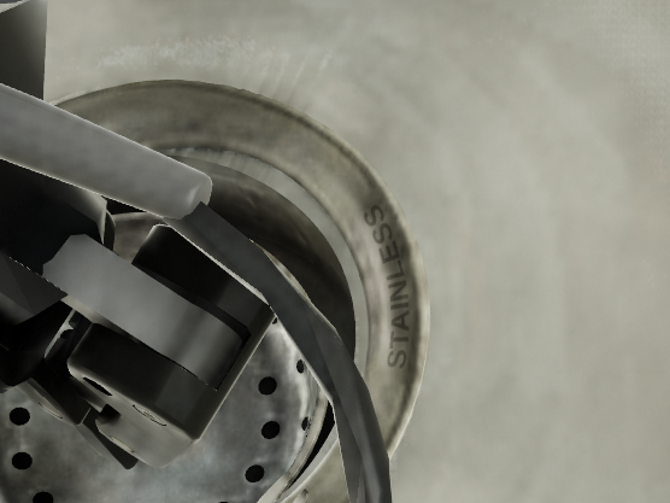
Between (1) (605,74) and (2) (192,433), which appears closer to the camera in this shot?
(2) (192,433)

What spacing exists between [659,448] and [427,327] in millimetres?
54

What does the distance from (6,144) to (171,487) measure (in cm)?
20.6

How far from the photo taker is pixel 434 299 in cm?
47.1

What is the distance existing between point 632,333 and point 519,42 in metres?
0.07

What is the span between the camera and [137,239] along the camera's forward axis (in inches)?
20.22

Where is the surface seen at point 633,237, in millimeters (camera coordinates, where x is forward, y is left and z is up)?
(460, -56, 3)

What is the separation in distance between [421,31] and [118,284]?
0.463 feet

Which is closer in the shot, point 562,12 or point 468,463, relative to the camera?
point 468,463

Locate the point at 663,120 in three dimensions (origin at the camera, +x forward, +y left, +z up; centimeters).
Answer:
(46.9, -6.3, 2.5)

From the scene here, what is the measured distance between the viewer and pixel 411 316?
47.0 centimetres

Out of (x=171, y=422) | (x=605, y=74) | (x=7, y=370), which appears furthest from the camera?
(x=605, y=74)

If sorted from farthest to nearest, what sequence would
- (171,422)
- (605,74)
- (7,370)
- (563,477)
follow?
(605,74)
(563,477)
(7,370)
(171,422)

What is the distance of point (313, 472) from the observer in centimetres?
46.3

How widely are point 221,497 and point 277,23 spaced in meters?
0.10

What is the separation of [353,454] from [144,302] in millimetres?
92

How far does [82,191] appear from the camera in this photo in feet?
1.20

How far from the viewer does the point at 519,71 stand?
18.94 inches

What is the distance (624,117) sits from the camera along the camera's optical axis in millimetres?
471

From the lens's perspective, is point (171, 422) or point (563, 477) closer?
point (171, 422)

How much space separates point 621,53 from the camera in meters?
0.48

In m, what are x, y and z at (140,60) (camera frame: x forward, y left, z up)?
(0.503, 0.040, 0.039)

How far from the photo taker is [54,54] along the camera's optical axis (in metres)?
0.51
